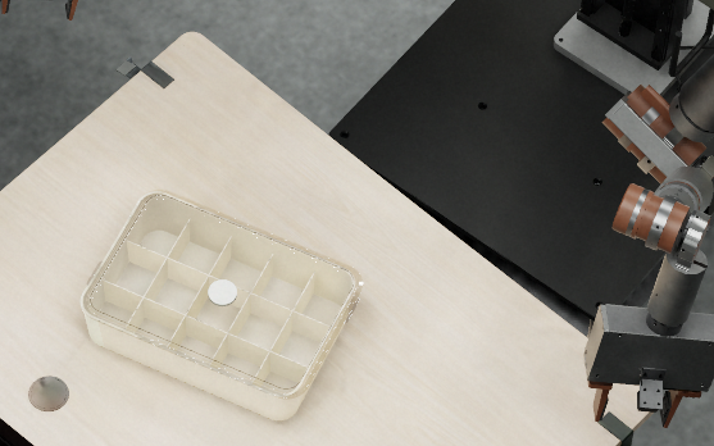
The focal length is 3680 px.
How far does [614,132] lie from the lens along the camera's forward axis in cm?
435.9

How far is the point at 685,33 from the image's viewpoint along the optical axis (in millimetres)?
5099

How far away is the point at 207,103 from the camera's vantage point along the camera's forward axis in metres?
4.735

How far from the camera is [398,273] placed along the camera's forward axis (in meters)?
4.608

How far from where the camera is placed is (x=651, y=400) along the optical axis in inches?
164.64

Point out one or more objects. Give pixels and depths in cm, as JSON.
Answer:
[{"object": "clear plastic lid", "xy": [269, 313], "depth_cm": 448.2}, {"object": "cable grommet", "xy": [50, 387], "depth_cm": 450.5}]

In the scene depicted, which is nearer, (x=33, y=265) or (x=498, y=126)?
(x=33, y=265)

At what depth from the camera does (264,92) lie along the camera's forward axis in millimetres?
4746

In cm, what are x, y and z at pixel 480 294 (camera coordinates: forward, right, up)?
(459.6, 15.4, -8.9)

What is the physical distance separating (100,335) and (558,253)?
0.720 metres

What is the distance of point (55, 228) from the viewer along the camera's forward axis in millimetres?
4628

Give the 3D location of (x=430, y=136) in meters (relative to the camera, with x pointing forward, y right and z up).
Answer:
(5.014, 0.099, 0.118)

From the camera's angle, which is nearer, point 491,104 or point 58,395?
point 58,395

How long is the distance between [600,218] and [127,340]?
0.781 meters

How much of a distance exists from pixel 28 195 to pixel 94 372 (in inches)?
10.68

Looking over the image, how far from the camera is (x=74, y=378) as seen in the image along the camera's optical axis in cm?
451.5

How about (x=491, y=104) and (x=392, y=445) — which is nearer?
(x=392, y=445)

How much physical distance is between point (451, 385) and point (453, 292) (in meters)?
0.132
